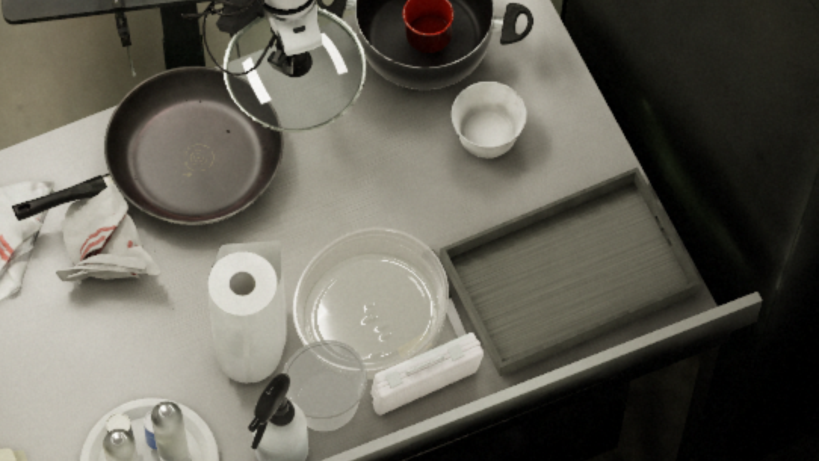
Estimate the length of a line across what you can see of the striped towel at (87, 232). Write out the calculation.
True span ≈ 15.0 cm
Opposite edges: (73, 202), (110, 277)
Span in the image = √((110 − 73)² + (277 − 202)²) = 84 px
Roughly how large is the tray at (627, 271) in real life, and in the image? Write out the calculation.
True span ≈ 39.1 cm
Opposite edges: (468, 313), (670, 227)
Span in the image = √((670 − 468)² + (313 − 227)²) = 220 px
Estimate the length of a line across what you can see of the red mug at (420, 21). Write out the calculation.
True span ≈ 8.8 cm
Opposite edges: (403, 21), (452, 21)
Span in the image = 452 − 403 = 49 px
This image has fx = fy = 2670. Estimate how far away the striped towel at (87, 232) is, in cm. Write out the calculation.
Depth = focal length × true span / span in the image = 2670 × 15.0 / 84 = 476.8 cm
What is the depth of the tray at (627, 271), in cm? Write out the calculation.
Depth = focal length × true span / span in the image = 2670 × 39.1 / 220 = 474.5 cm
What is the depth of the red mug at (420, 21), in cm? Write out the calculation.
Depth = focal length × true span / span in the image = 2670 × 8.8 / 49 = 479.5 cm
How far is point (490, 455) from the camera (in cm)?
516.6
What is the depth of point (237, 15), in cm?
440.0
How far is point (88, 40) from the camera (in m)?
5.88
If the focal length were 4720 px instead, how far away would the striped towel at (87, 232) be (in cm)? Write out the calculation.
Depth = focal length × true span / span in the image = 4720 × 15.0 / 84 = 842.9 cm
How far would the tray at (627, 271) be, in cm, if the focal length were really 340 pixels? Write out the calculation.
Depth = focal length × true span / span in the image = 340 × 39.1 / 220 = 60.4 cm
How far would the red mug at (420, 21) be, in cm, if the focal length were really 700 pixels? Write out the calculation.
Depth = focal length × true span / span in the image = 700 × 8.8 / 49 = 125.7 cm
